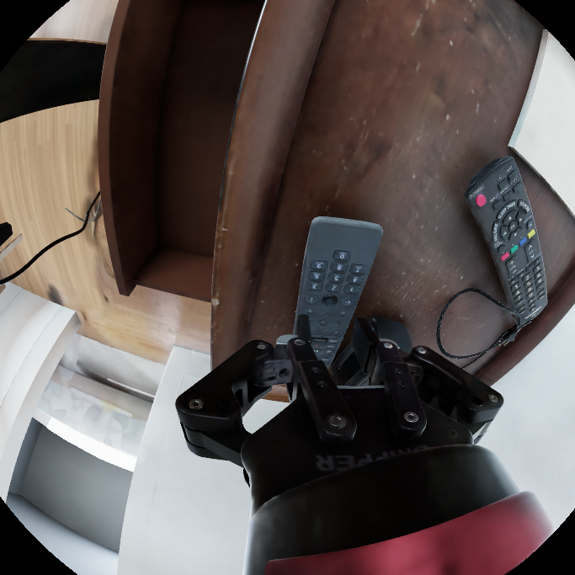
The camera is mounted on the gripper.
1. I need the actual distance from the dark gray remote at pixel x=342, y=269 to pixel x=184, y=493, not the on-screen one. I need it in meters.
1.276 meters
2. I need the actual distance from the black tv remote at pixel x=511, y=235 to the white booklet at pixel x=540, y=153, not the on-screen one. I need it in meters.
0.076 meters
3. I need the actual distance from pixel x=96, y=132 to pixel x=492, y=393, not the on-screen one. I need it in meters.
1.168 meters
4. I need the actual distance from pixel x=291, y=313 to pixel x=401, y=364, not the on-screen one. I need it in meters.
0.138 meters
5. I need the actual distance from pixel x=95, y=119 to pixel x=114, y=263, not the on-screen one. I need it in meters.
0.870 meters
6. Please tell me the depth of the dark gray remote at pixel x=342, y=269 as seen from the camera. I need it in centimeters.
16.0 centimeters
